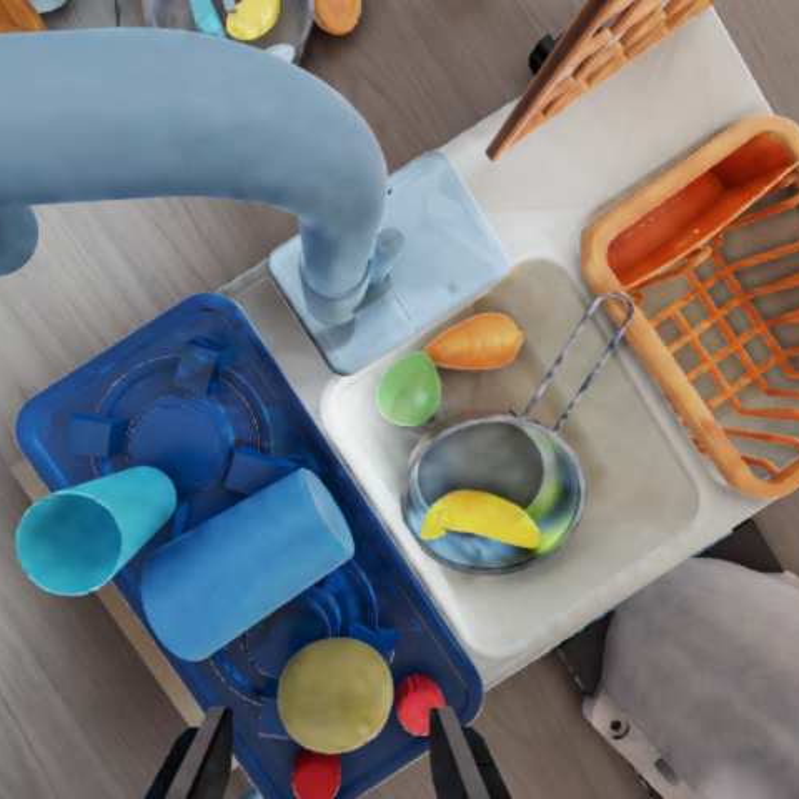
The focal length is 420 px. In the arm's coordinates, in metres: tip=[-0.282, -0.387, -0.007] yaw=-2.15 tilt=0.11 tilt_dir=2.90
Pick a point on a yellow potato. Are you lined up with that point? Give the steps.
Yellow potato: at (335, 673)
Spot straight below the gripper: (330, 696)
Offset right in the picture ≈ 0.003 m
Offset up in the picture ≈ 0.005 m
Picture right, in the arm's axes = (cos(yaw), sin(yaw)) = (cos(-2.15), sin(-2.15)) = (-0.547, -0.837)
Picture up, in the arm's axes = (-sin(yaw), cos(yaw)) = (0.837, -0.547)
Move = offset right × picture right + offset up × picture up = 0.003 × (-0.547, -0.837) + 0.005 × (0.837, -0.547) = (0.003, -0.005) m
New position = tip + move = (-0.282, -0.387) + (0.003, -0.005) = (-0.279, -0.392) m
Length of the move = √(0.003² + (-0.005)²) = 0.006 m
Lined up (within 0.02 m)? 0.006 < 0.02, so yes
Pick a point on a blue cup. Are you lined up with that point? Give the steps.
Blue cup: at (242, 543)
Spot straight below the gripper: (330, 696)
Offset right in the picture ≈ -0.031 m
Offset up in the picture ≈ 0.058 m
Picture right, in the arm's axes = (cos(yaw), sin(yaw)) = (cos(-2.15), sin(-2.15)) = (-0.547, -0.837)
Picture up, in the arm's axes = (-sin(yaw), cos(yaw)) = (0.837, -0.547)
Move = offset right × picture right + offset up × picture up = -0.031 × (-0.547, -0.837) + 0.058 × (0.837, -0.547) = (0.066, -0.006) m
New position = tip + move = (-0.282, -0.387) + (0.066, -0.006) = (-0.216, -0.393) m
Length of the move = √(0.066² + (-0.006)²) = 0.066 m
Lined up (within 0.02 m)? 0.066 ≥ 0.02, so no
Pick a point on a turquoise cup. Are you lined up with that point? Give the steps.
Turquoise cup: at (110, 531)
Spot straight below the gripper: (330, 696)
Offset right in the picture ≈ -0.086 m
Offset up in the picture ≈ 0.055 m
Picture right, in the arm's axes = (cos(yaw), sin(yaw)) = (cos(-2.15), sin(-2.15)) = (-0.547, -0.837)
Picture up, in the arm's axes = (-sin(yaw), cos(yaw)) = (0.837, -0.547)
Move = offset right × picture right + offset up × picture up = -0.086 × (-0.547, -0.837) + 0.055 × (0.837, -0.547) = (0.093, 0.042) m
New position = tip + move = (-0.282, -0.387) + (0.093, 0.042) = (-0.189, -0.345) m
Length of the move = √(0.093² + 0.042²) = 0.102 m
Lined up (within 0.02 m)? 0.102 ≥ 0.02, so no
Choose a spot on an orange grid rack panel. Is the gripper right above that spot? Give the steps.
Orange grid rack panel: at (650, 27)
Spot straight below the gripper: (330, 696)
Offset right in the picture ≈ 0.129 m
Offset up in the picture ≈ 0.258 m
Picture right, in the arm's axes = (cos(yaw), sin(yaw)) = (cos(-2.15), sin(-2.15)) = (-0.547, -0.837)
Picture up, in the arm's axes = (-sin(yaw), cos(yaw)) = (0.837, -0.547)
Move = offset right × picture right + offset up × picture up = 0.129 × (-0.547, -0.837) + 0.258 × (0.837, -0.547) = (0.145, -0.249) m
New position = tip + move = (-0.282, -0.387) + (0.145, -0.249) = (-0.137, -0.636) m
Length of the move = √(0.145² + (-0.249)²) = 0.288 m
Lined up (within 0.02 m)? 0.288 ≥ 0.02, so no
